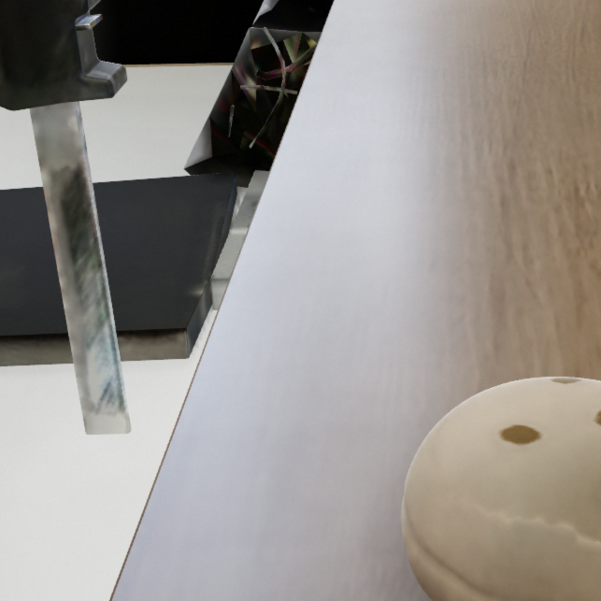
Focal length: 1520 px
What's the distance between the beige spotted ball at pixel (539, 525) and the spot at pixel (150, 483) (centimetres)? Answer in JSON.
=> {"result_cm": 148.4}
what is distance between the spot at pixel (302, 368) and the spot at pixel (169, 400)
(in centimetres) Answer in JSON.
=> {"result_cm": 153.1}
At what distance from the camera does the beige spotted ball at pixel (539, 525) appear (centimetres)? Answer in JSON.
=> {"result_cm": 20.0}
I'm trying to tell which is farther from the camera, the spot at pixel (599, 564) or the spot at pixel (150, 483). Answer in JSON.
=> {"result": "spot at pixel (150, 483)"}
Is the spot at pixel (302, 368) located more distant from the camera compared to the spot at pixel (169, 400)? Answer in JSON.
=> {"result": false}
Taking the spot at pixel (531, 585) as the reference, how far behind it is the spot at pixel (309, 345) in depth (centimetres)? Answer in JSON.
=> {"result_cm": 12.8}
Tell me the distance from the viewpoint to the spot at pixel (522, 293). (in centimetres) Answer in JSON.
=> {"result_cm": 34.7}
